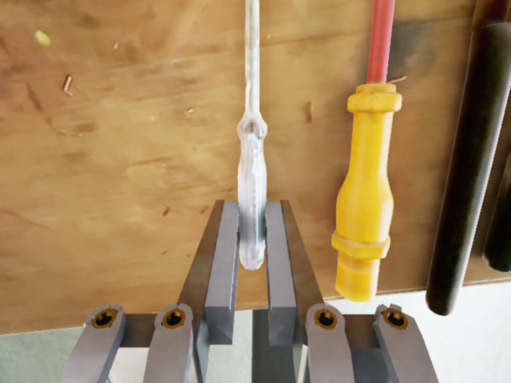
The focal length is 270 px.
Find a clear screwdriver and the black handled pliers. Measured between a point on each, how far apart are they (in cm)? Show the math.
Clear screwdriver: at (254, 187), depth ≈ 12.7 cm
Black handled pliers: at (480, 123), depth ≈ 13.8 cm
Difference in the image plane ≈ 11.8 cm
Depth difference = 13.8 − 12.7 = 1.1 cm
Straight-line distance = √(difference in the image plane² + depth difference²) = √(11.8² + 1.1²) = 11.9 cm
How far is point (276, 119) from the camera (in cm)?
15.3
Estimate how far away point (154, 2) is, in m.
0.135
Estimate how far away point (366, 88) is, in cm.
13.1
